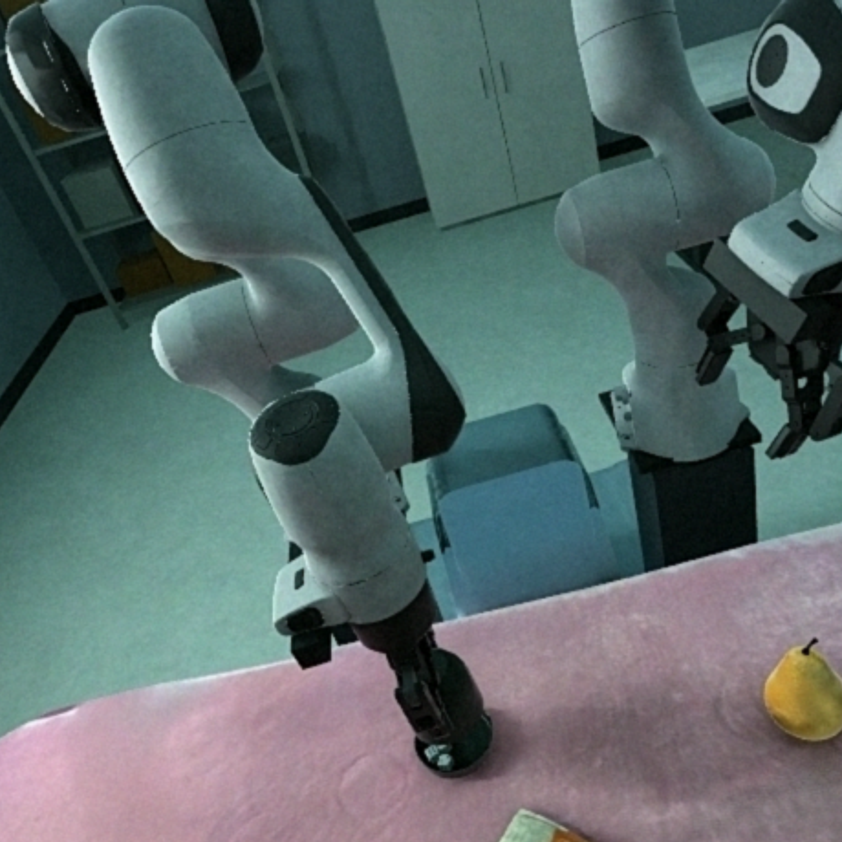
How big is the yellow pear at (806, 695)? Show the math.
True span: about 7.0 cm
Endpoints: (772, 718), (839, 675)
Span in the image = sqrt((839 - 772)^2 + (718 - 675)^2) = 80 px
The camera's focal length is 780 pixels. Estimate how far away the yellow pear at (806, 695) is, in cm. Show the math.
Depth = focal length * true span / span in the image = 780 * 7.0 / 80 = 68.2 cm
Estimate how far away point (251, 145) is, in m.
0.610
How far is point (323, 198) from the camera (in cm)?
62.4
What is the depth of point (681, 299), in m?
0.931
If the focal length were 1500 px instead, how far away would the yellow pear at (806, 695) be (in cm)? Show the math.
Depth = focal length * true span / span in the image = 1500 * 7.0 / 80 = 131.2 cm
